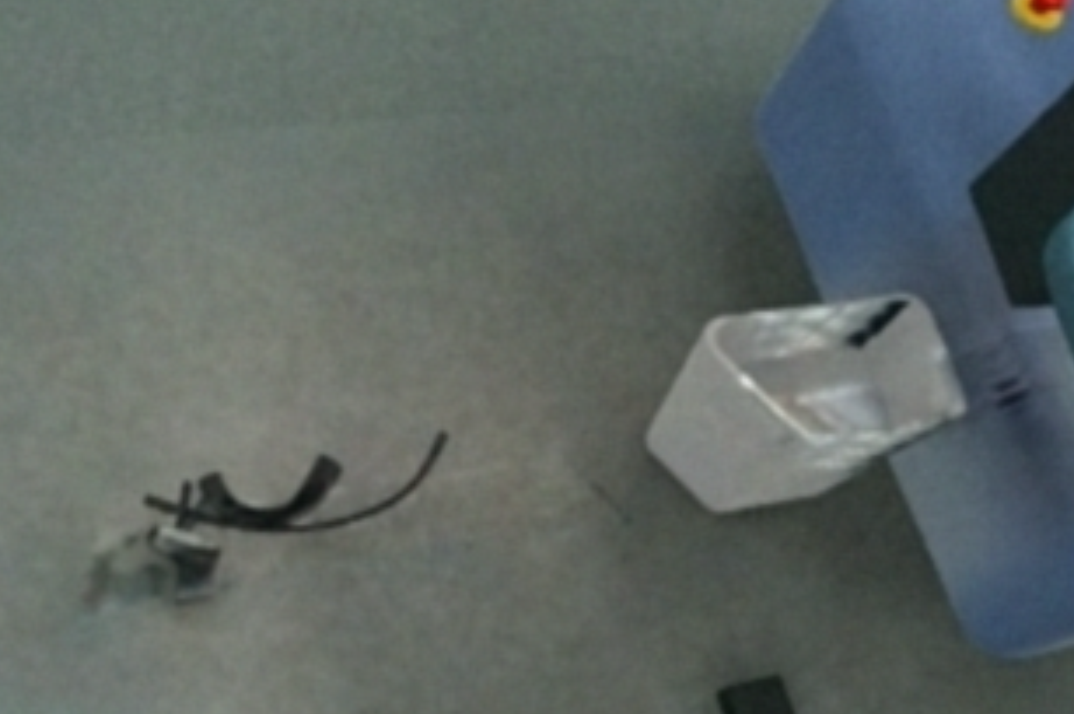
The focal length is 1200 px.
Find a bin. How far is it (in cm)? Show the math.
Pixel: (865, 369)
Endpoints: (650, 427), (954, 372)
Size in pixels = √((954 - 650)² + (427 - 372)²) = 309 px
Physical size ≈ 32.3 cm
Distance from the camera = focal length · physical size / size in pixels = 1200 · 32.3 / 309 = 125.4 cm
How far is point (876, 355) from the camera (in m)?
1.324
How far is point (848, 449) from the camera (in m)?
1.227
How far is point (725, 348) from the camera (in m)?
1.255
